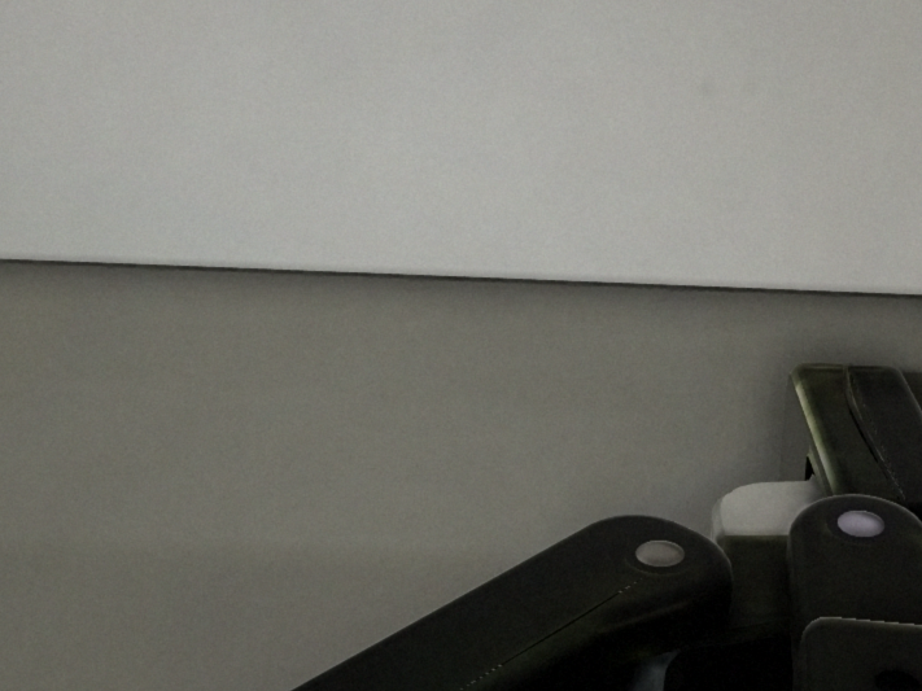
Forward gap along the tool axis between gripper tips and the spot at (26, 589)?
The spot at (26, 589): 0.7 centimeters.
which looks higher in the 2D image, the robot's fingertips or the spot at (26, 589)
In the 2D image, the robot's fingertips appear higher than the spot at (26, 589).
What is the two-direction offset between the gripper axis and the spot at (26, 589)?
Move 10.5 centimeters left and 2.8 centimeters down.
